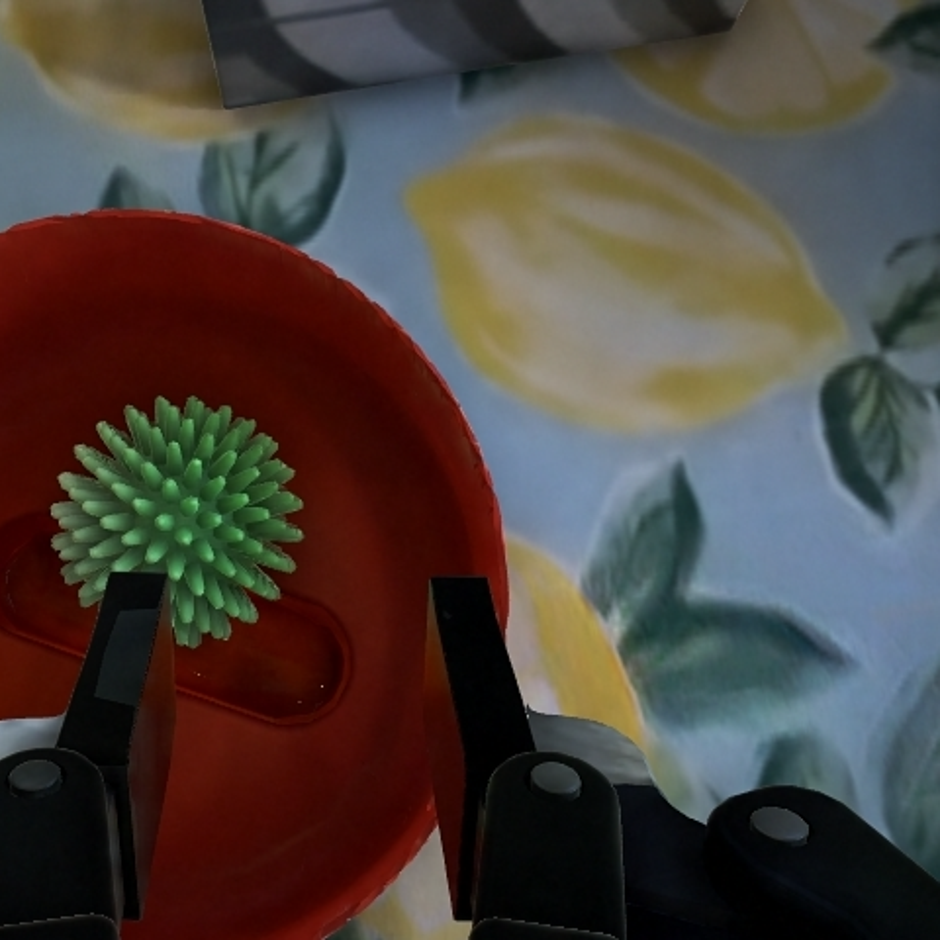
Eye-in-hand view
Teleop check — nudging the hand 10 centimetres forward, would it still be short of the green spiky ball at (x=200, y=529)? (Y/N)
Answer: N.
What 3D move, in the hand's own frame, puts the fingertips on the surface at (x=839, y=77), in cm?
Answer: Move the gripper 11.7 centimetres to the right, 4.5 centimetres up and 15.9 centimetres forward.
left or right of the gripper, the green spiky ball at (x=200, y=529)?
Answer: Left, that's it.
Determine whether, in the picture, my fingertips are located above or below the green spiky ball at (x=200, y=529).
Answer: In the picture, the fingertips are below the green spiky ball at (x=200, y=529).
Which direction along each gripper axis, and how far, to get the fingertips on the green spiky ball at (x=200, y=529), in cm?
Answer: The TCP reaches the green spiky ball at (x=200, y=529) after a tool-frame translation of 1.7 centimetres to the left, 1.3 centimetres down and 5.5 centimetres forward.
